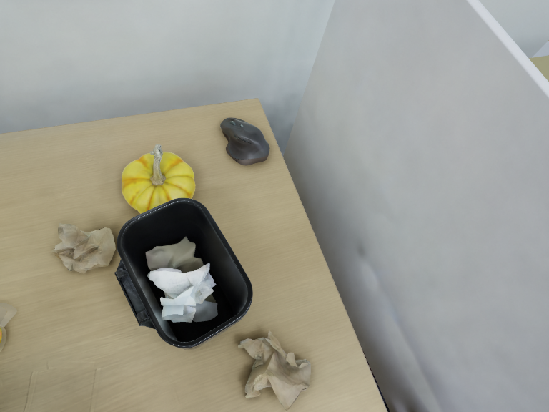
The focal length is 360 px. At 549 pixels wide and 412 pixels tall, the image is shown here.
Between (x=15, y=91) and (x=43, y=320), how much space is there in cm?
47.4

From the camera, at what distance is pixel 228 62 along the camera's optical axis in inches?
33.79

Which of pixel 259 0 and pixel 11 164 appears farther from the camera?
pixel 259 0

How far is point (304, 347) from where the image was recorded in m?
0.62

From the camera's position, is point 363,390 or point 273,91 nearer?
point 363,390

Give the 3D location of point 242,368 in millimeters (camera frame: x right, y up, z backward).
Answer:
(-51, -261, -587)

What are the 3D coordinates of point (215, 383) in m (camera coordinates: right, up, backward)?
(-0.092, -0.277, -0.571)

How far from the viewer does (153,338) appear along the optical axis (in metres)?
0.58

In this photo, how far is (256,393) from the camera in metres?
0.56

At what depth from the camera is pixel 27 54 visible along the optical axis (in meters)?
0.68

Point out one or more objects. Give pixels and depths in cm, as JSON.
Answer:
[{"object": "dark grey computer mouse", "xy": [244, 133], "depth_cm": 74.0}, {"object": "crumpled tissues", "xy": [174, 304], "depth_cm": 49.4}, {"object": "brown crumpled paper", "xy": [278, 371], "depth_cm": 56.5}]

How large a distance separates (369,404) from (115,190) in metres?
0.58

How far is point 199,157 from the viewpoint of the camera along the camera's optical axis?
751 millimetres

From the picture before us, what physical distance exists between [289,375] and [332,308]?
14.4 cm

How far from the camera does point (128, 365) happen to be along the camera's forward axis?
561mm

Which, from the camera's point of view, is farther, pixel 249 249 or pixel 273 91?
pixel 273 91

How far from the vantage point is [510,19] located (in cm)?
107.0

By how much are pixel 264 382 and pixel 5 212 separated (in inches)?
20.75
